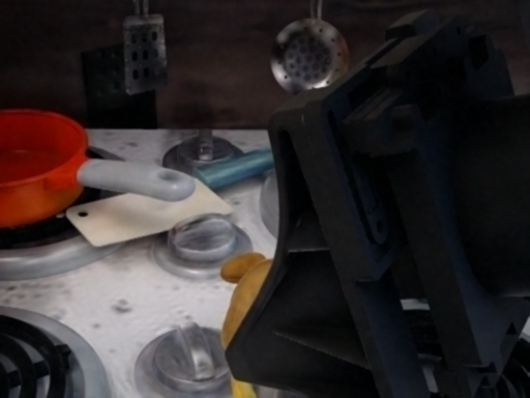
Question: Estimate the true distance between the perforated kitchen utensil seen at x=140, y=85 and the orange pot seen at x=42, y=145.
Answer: 68mm.

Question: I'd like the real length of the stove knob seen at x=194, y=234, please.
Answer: 36mm.

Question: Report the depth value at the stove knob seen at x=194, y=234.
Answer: 438mm.

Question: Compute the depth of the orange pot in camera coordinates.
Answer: 492mm.

